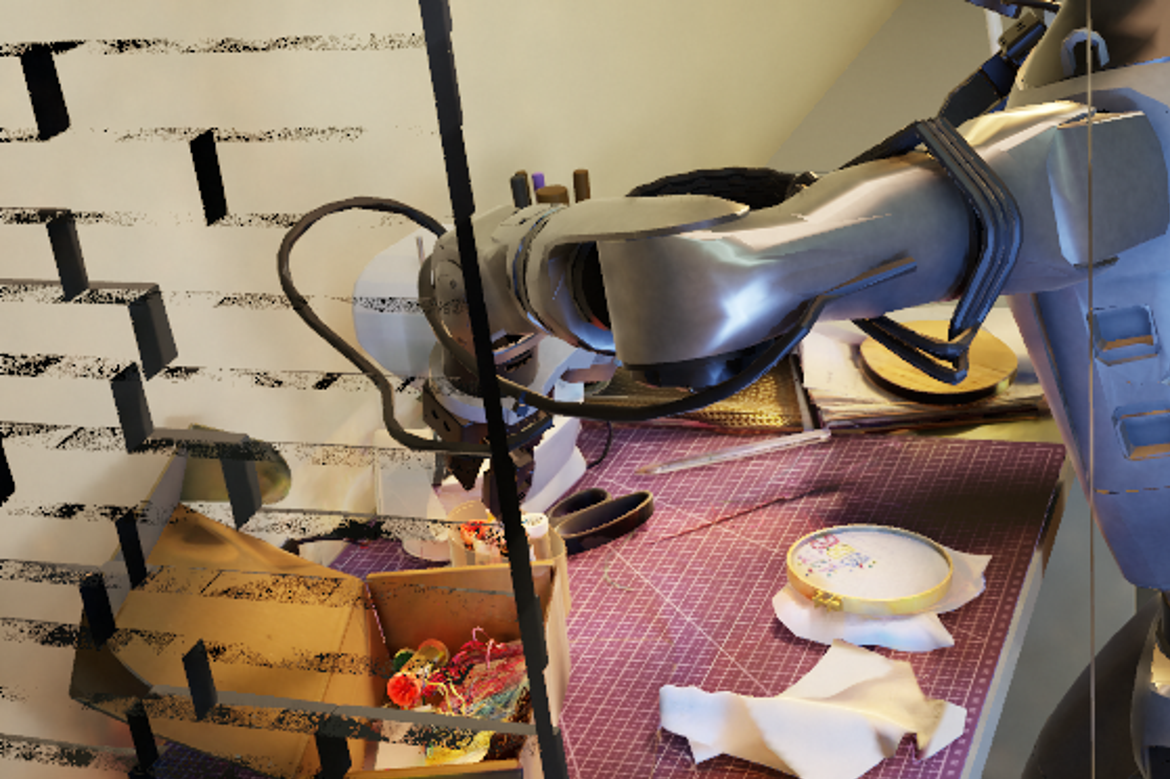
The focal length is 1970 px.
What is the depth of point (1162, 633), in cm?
111.3
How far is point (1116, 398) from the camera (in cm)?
96.5
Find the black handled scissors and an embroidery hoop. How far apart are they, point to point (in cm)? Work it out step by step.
Black handled scissors: pixel (568, 514), depth ≈ 132.2 cm
Embroidery hoop: pixel (865, 562), depth ≈ 119.8 cm
Difference across the image ≈ 18.9 cm
Depth difference = 132.2 - 119.8 = 12.4 cm
Distance = sqrt(difference across the image^2 + depth difference^2) = sqrt(18.9^2 + 12.4^2) = 22.6 cm
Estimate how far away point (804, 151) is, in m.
2.112
